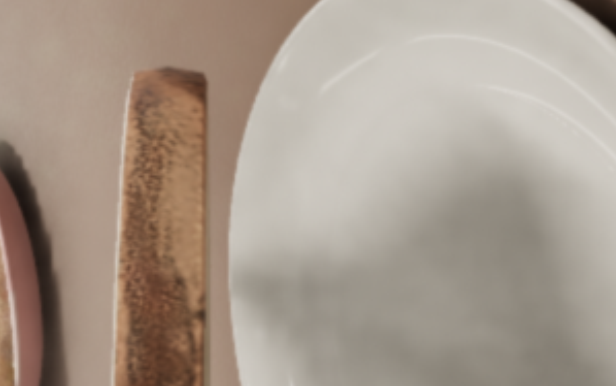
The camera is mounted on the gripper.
How far is pixel (132,124) to the bread slice @ (153,310)?
Options: 34 millimetres | 164 millimetres | 75 millimetres | 15 millimetres
34 millimetres
what is distance of the bread slice @ (153,310) to the camera
Options: 89 millimetres | 154 millimetres
154 millimetres
Let me check the distance from pixel (485,27) to pixel (392,283).
Options: 78 millimetres | 50 millimetres
78 millimetres
What distance separates pixel (431,347) from pixel (522,275)?
Options: 40 millimetres | 21 millimetres
40 millimetres
300 millimetres: is pixel (485,27) farther than that from the camera?
Options: Yes | No
No
What distance is pixel (522,275) from the camera at?
Options: 234 millimetres | 150 millimetres
234 millimetres
